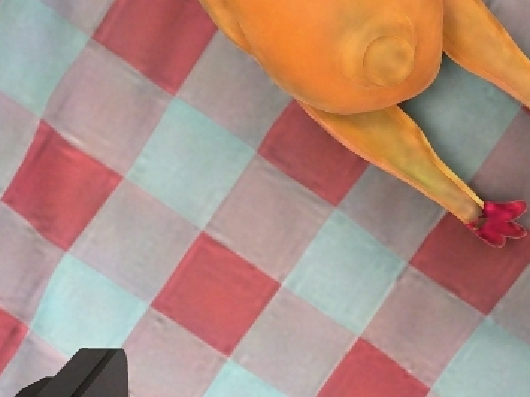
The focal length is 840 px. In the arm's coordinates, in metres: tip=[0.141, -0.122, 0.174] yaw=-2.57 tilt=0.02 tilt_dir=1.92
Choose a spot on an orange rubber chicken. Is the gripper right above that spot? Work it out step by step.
Orange rubber chicken: at (344, 58)
Spot straight below the gripper: (372, 173)
Gap right in the picture ≈ -0.010 m
Gap up in the picture ≈ 0.051 m
Picture right, in the arm's axes = (cos(yaw), sin(yaw)) = (cos(-2.57), sin(-2.57)) = (-0.841, -0.541)
Picture up, in the arm's axes = (-sin(yaw), cos(yaw)) = (0.541, -0.841)
Move = gap right × picture right + gap up × picture up = -0.010 × (-0.841, -0.541) + 0.051 × (0.541, -0.841) = (0.036, -0.037) m
Goal = tip + move = (0.141, -0.122) + (0.036, -0.037) = (0.177, -0.159) m
Distance to move = √(0.036² + (-0.037)²) = 0.052 m
Lined up (within 0.02 m)? 0.052 ≥ 0.02, so no
